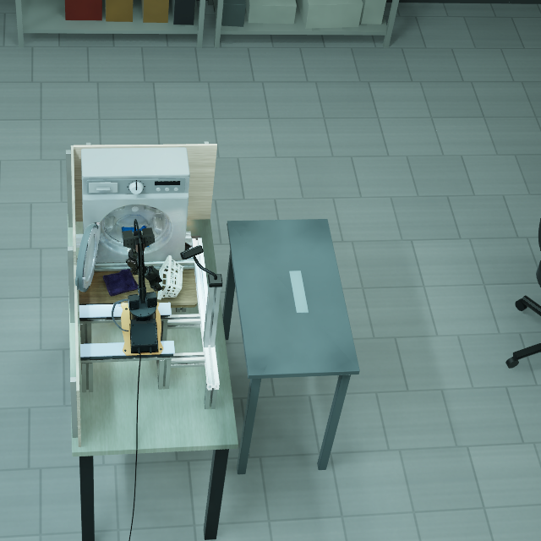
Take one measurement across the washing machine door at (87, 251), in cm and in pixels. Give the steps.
Real span ≈ 24.4 cm
Endpoints: (81, 291), (92, 223)
Span in the image = sqrt((92 - 81)^2 + (291 - 223)^2) = 69 px
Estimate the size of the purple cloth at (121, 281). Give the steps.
Real span ≈ 11.1 cm
Endpoints: (106, 286), (134, 278)
Span in the image = sqrt((134 - 106)^2 + (286 - 278)^2) = 29 px
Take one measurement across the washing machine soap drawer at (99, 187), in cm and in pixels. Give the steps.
Real span ≈ 9.9 cm
Endpoints: (88, 187), (117, 187)
Span in the image = 117 - 88 = 29 px
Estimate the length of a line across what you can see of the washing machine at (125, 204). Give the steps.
Real span ≈ 37.6 cm
Endpoints: (82, 205), (188, 204)
Span in the image = sqrt((188 - 82)^2 + (205 - 204)^2) = 106 px
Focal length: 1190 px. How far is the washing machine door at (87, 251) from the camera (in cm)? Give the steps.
Depth = focal length * real span / span in the image = 1190 * 24.4 / 69 = 420.8 cm
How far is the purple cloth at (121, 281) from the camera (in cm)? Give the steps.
Depth = focal length * real span / span in the image = 1190 * 11.1 / 29 = 455.5 cm
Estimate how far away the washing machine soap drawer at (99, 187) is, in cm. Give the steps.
Depth = focal length * real span / span in the image = 1190 * 9.9 / 29 = 406.2 cm
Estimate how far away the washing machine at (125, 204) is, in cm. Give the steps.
Depth = focal length * real span / span in the image = 1190 * 37.6 / 106 = 422.1 cm
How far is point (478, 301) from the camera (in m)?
5.75
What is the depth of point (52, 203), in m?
5.88
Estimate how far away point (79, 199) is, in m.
4.72
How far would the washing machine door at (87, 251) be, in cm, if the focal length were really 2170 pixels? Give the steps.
Depth = focal length * real span / span in the image = 2170 * 24.4 / 69 = 767.4 cm
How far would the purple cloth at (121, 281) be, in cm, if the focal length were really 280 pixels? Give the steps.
Depth = focal length * real span / span in the image = 280 * 11.1 / 29 = 107.2 cm
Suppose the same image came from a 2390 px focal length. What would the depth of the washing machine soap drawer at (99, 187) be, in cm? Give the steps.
Depth = focal length * real span / span in the image = 2390 * 9.9 / 29 = 815.9 cm
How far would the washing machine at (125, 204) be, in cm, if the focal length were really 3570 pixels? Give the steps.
Depth = focal length * real span / span in the image = 3570 * 37.6 / 106 = 1266.3 cm
